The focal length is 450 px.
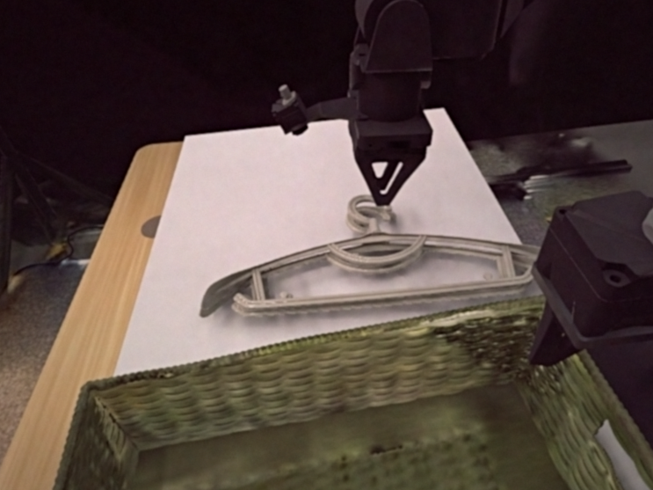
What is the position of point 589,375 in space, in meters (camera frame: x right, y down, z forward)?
(0.192, 0.095, 0.329)

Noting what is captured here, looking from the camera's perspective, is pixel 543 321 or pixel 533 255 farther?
pixel 533 255

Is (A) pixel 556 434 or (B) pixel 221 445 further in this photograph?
(B) pixel 221 445

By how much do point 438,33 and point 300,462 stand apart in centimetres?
38.5

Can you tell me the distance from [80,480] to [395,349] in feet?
0.84

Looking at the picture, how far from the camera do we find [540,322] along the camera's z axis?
212 mm

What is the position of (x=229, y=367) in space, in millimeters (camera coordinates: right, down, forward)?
(-78, 99, 366)

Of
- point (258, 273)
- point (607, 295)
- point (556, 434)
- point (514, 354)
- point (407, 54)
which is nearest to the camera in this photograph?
point (607, 295)

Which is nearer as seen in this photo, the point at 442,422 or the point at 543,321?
the point at 543,321

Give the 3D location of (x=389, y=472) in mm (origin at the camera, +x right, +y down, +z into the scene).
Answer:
(56, 202, 401)

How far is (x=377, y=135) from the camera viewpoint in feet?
1.26

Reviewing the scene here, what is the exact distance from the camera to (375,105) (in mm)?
393

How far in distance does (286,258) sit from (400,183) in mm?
182

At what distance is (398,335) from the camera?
37.8 centimetres

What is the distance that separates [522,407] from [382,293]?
0.580 ft

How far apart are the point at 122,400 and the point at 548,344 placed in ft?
1.08

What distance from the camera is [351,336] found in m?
0.36

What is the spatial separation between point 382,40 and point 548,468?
0.39m

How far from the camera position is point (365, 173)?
432 mm

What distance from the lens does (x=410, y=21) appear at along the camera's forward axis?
1.106 ft

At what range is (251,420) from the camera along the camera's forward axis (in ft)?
1.39

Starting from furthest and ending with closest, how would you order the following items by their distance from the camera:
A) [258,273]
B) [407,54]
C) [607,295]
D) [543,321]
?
[258,273] → [407,54] → [543,321] → [607,295]

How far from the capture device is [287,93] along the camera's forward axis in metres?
0.40
